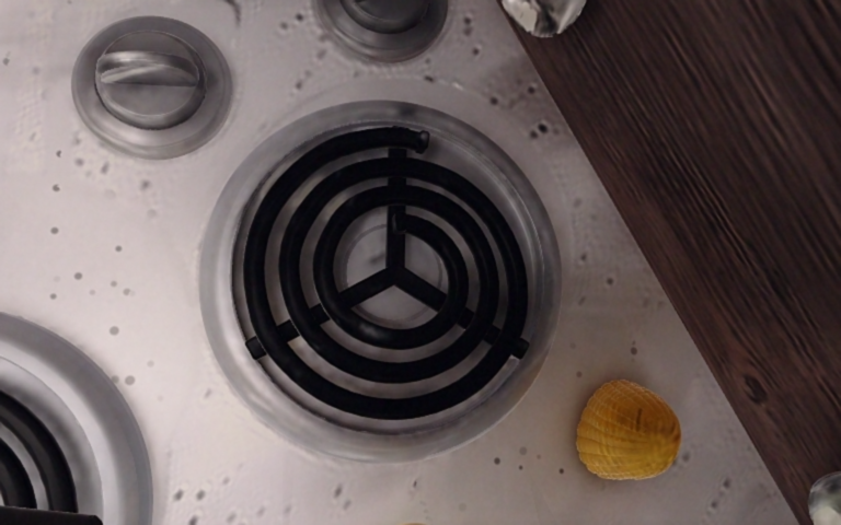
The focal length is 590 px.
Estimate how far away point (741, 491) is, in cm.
23.8
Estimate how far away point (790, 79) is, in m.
0.16
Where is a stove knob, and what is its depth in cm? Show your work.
Position in the image: (164, 78)
Opposite edges: (150, 30), (150, 130)
Apparent span = 130 - 30 = 100 px
Real span ~ 3.5 cm
Distance from the camera = focal length * real span / apparent span = 590 * 3.5 / 100 = 20.6 cm
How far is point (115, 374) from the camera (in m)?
0.19
